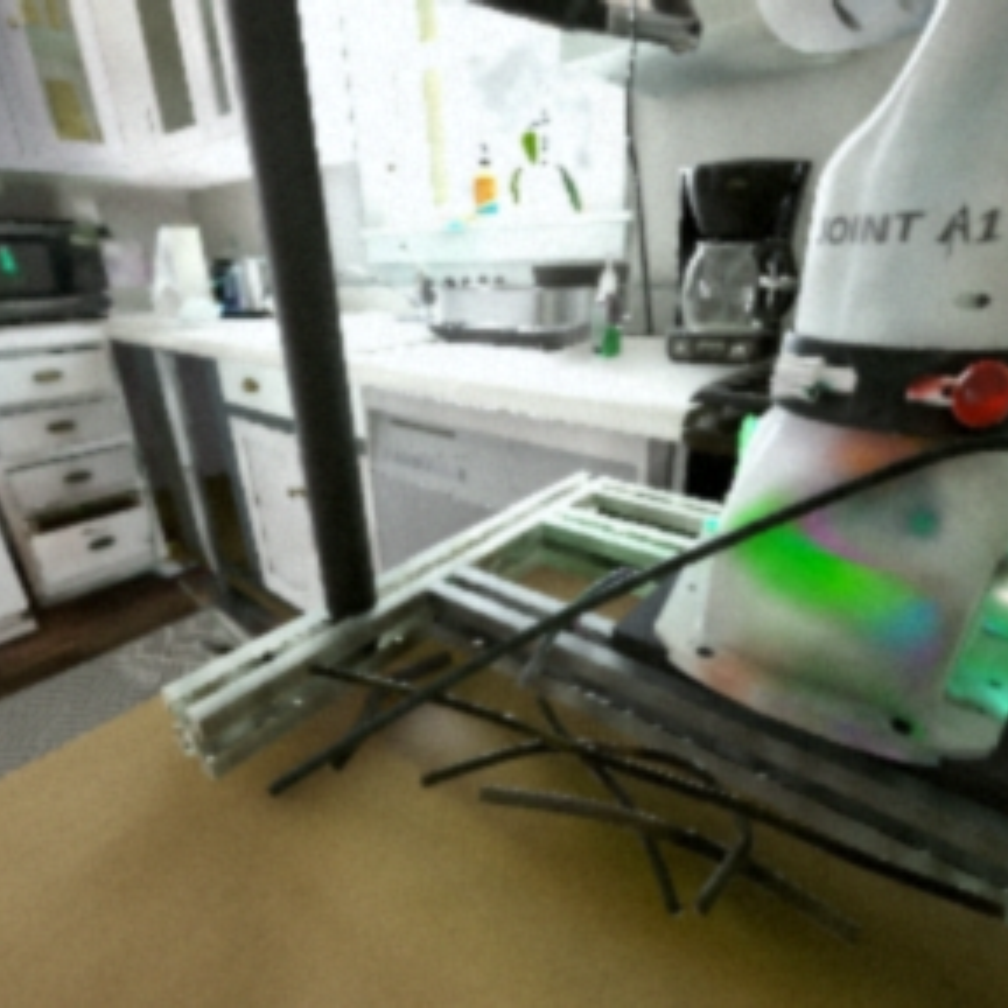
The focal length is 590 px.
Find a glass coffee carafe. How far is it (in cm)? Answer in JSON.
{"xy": [722, 281], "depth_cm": 95.1}
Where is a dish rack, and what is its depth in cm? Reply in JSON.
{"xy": [572, 299], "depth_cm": 110.4}
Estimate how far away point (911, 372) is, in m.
0.250
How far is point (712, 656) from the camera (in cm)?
27.8
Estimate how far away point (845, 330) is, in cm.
27.6
